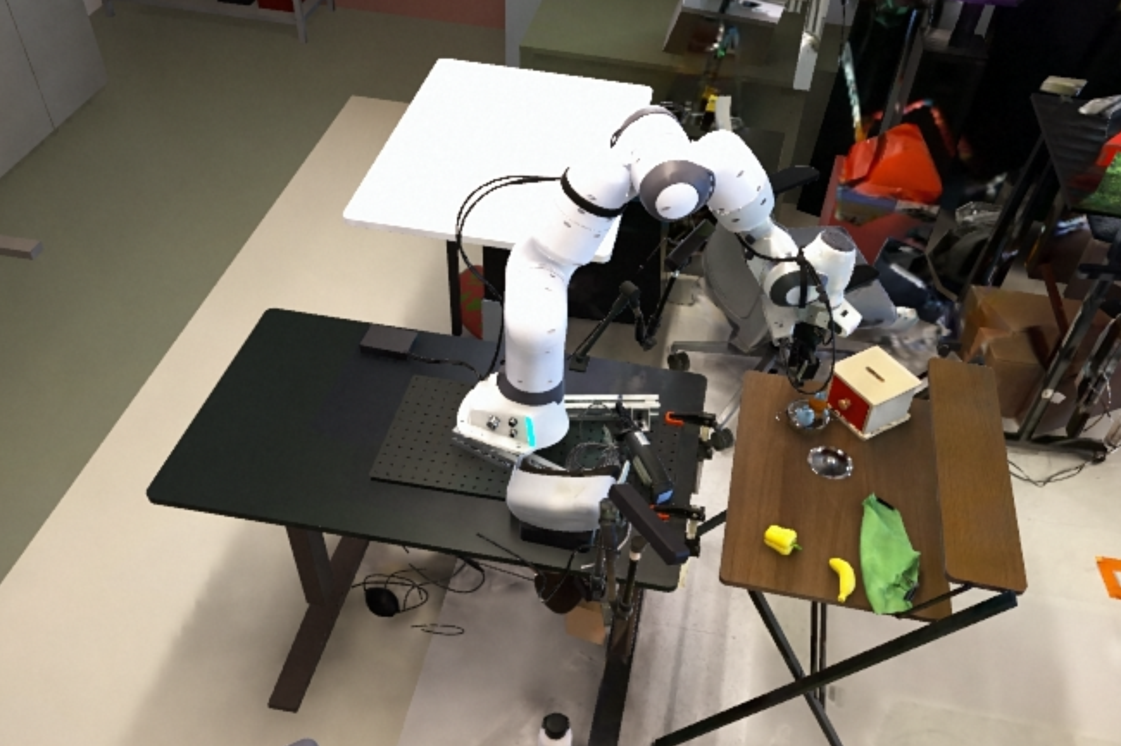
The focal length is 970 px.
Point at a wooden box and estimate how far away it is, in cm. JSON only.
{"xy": [864, 402], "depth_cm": 213.4}
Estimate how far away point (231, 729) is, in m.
2.335
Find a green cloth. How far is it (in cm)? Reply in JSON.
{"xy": [892, 557], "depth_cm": 192.1}
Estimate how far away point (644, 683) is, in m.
2.502
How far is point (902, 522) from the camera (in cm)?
201.9
